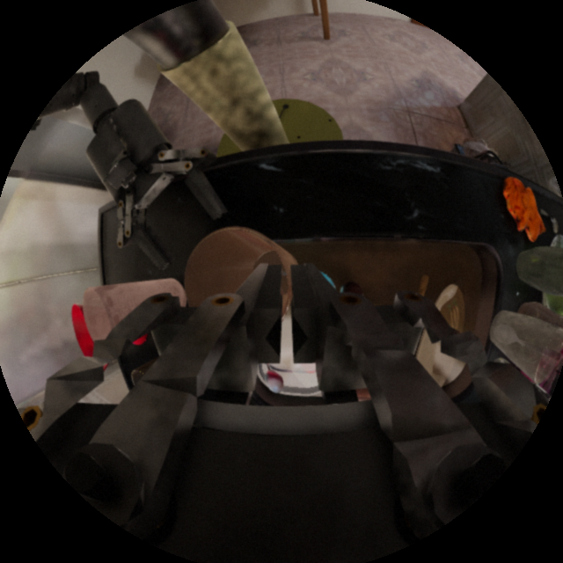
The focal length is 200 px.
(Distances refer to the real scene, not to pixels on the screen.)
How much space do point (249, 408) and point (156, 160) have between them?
9.17 inches

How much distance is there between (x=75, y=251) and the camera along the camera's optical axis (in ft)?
1.573

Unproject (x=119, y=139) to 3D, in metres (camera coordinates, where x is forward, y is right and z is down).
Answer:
(0.132, -0.180, -0.157)

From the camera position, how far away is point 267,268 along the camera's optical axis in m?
0.102

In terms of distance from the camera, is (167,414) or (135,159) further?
(135,159)

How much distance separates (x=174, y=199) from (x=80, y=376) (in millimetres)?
343

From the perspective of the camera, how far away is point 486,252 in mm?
219

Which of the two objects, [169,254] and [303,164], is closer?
[169,254]

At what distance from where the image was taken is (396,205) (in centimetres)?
22.3

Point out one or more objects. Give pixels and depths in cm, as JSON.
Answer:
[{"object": "clear drinking glass", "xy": [501, 324], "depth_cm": 17.7}]

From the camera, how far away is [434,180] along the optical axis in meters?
0.203

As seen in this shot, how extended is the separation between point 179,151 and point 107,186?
0.101m

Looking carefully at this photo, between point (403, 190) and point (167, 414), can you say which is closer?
point (167, 414)

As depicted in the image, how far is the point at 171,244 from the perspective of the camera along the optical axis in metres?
0.301

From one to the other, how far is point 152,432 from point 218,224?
0.292 m

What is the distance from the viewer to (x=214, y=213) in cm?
18.5

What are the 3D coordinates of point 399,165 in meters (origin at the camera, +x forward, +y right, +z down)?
(0.212, 0.162, -0.158)

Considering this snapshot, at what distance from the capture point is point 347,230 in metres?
0.243
